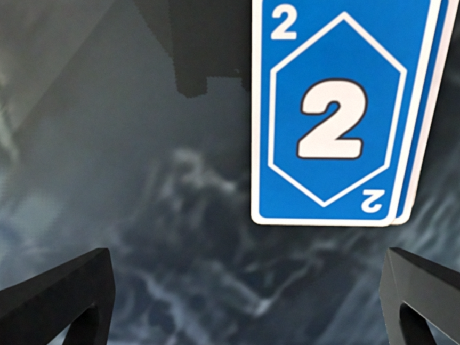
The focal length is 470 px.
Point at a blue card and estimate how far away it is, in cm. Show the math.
Pixel: (343, 131)
Endpoints: (251, 101), (419, 103)
Size in pixels = sqrt((419 - 251)^2 + (103 - 101)^2) = 168 px
Physical size: about 5.6 cm
Depth = focal length * physical size / size in pixels = 470 * 5.6 / 168 = 15.7 cm
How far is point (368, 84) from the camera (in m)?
0.156
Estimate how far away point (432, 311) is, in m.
0.090
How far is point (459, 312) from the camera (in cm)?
8.0
